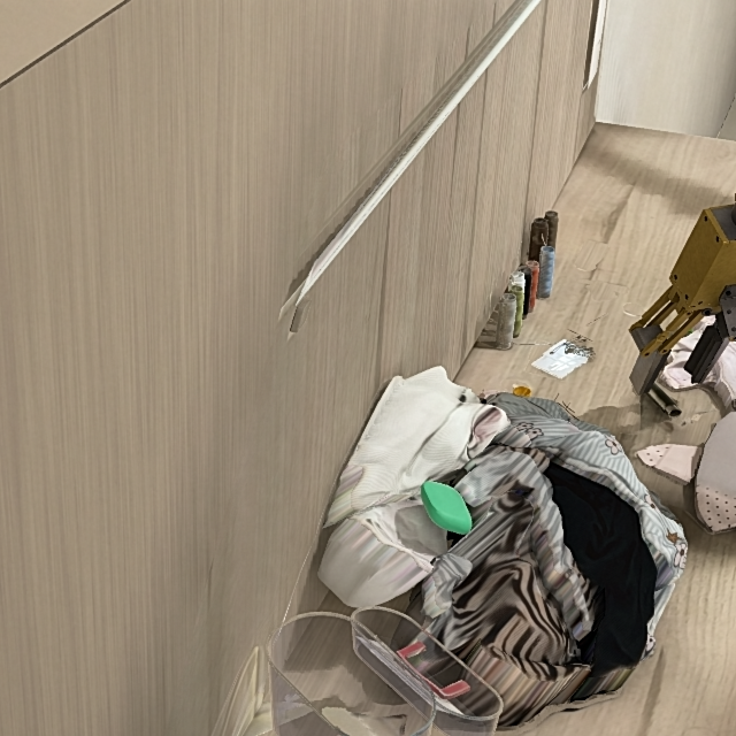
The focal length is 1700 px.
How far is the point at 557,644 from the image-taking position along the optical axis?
1.289 m

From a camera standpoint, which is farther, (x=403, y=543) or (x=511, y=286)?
(x=511, y=286)

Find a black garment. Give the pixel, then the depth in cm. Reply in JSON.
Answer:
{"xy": [621, 599], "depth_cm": 132.7}

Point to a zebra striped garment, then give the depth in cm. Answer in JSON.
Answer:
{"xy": [559, 561], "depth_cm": 130.9}

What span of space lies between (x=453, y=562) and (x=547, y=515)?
0.276 ft

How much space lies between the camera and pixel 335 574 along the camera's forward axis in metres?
1.301

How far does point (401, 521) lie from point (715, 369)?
0.483m

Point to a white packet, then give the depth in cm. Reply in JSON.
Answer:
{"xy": [558, 368], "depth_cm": 170.6}

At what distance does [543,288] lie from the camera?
1828 millimetres

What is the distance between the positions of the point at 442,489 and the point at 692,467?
1.045 ft

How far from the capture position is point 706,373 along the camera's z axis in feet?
5.362

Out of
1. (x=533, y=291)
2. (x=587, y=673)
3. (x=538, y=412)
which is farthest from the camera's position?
(x=533, y=291)

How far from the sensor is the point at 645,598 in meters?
1.356

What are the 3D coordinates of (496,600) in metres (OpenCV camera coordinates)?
(0.097, 0.177, 1.292)

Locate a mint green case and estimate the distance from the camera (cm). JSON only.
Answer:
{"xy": [451, 516], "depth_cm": 131.5}

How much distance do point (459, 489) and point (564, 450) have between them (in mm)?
117

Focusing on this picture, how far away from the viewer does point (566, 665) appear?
1280 mm

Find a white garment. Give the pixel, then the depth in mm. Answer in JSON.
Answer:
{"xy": [373, 567], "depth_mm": 1278}

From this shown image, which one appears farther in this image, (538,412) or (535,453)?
(538,412)

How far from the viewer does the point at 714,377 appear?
168.2 cm

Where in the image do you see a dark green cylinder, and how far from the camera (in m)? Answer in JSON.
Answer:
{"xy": [661, 404], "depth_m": 1.642}

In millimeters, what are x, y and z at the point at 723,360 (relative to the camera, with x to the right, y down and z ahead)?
(352, -7, 1683)

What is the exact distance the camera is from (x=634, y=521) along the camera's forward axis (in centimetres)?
138.9
